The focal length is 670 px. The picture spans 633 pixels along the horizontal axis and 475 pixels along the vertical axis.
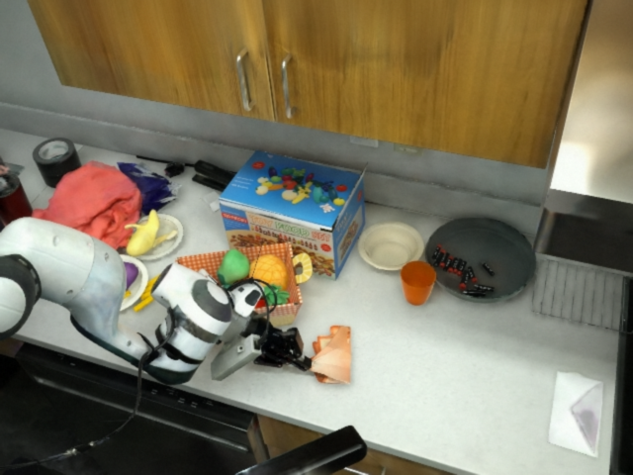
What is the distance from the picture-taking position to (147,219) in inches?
66.42

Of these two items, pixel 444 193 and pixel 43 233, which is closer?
pixel 43 233

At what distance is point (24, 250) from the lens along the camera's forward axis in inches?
34.79

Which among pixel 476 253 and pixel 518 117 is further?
pixel 476 253

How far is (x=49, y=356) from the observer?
154.1 cm

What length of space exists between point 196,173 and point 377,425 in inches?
35.28

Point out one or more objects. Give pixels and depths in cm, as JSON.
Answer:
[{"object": "orange cup", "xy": [416, 273], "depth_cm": 150.1}, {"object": "green toy fruit", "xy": [237, 269], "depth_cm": 146.6}, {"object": "dark blue crumpled packet", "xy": [155, 195], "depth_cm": 175.2}, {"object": "blue toy food box", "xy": [288, 207], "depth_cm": 148.1}, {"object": "peach cloth", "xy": [334, 357], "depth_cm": 138.7}, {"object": "dark gray pan", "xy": [472, 244], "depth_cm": 160.0}]

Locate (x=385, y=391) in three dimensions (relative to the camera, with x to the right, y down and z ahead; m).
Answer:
(0.140, 0.312, 1.352)

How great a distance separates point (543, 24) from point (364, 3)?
9.71 inches

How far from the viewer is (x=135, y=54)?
116.7 centimetres

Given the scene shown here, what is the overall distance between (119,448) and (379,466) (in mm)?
808

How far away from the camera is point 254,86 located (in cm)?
112.5

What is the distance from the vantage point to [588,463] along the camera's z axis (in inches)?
48.20

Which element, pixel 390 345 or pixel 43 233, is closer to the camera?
pixel 43 233

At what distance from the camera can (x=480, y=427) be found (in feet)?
4.217

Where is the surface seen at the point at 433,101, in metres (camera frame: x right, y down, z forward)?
(0.180, -0.209, 1.024)

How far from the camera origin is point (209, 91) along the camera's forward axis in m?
1.168

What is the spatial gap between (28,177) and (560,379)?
4.885 feet
